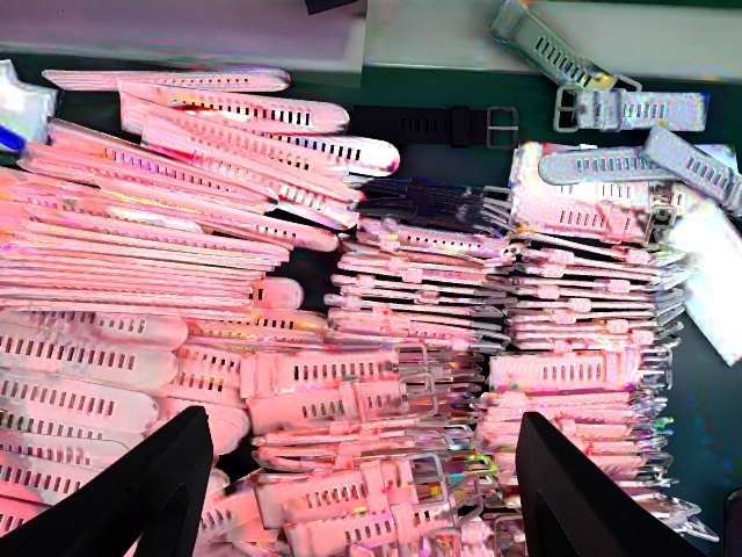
distance from fingertips to the short pink strap at <351, 395>? Answer: Roughly 0.158m
How much lateral travel brings the tool tip in line with the point at <310, 247>? Answer: Left: 0.037m
From the fingertips, how far forward (along the gripper axis) is the point at <202, 78>? Answer: Roughly 0.222m
